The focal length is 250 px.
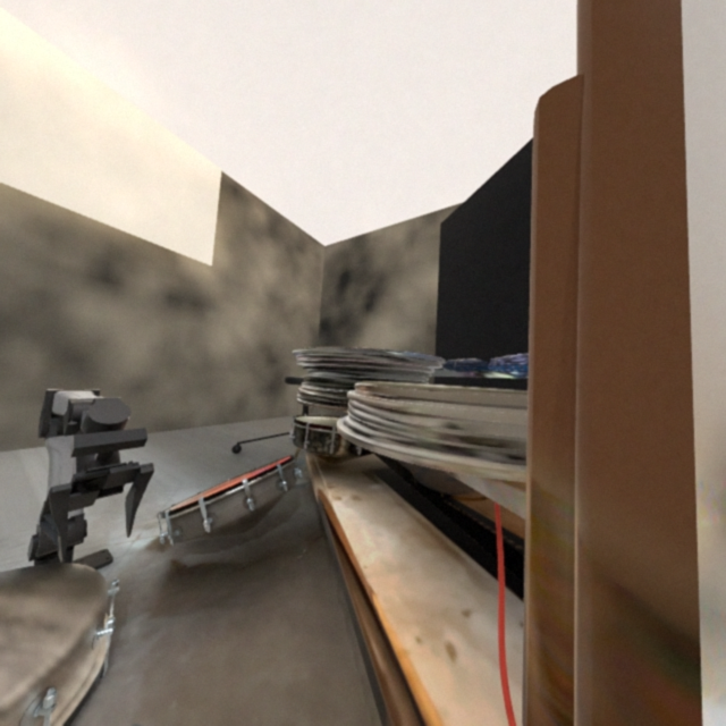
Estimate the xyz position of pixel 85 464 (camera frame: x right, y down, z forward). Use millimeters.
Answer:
(-493, 180, 436)

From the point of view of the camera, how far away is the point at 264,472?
0.724 meters

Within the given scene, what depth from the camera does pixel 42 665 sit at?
1.106 feet

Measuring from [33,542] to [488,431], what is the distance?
967mm

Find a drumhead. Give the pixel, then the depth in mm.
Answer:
(450, 390), 258 mm

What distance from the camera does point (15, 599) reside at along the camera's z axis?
1.256 feet

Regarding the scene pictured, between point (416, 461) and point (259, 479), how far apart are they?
24.71 inches

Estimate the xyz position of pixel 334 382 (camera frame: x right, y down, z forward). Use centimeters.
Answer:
(-7.3, 5.0, 61.9)

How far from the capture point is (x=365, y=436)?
30.5cm

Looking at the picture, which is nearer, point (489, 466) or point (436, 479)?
point (489, 466)

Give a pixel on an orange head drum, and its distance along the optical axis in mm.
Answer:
(259,490), 704 mm

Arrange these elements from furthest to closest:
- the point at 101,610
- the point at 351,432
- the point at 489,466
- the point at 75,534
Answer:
the point at 75,534 → the point at 101,610 → the point at 351,432 → the point at 489,466

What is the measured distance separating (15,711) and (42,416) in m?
0.554

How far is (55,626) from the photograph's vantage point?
0.375 metres

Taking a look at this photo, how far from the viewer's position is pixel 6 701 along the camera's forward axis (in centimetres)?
30.2

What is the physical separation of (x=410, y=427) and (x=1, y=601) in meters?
0.677

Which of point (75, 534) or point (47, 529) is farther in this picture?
point (75, 534)

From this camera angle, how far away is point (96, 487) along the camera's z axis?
0.438m

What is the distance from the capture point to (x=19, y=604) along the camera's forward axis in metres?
0.380
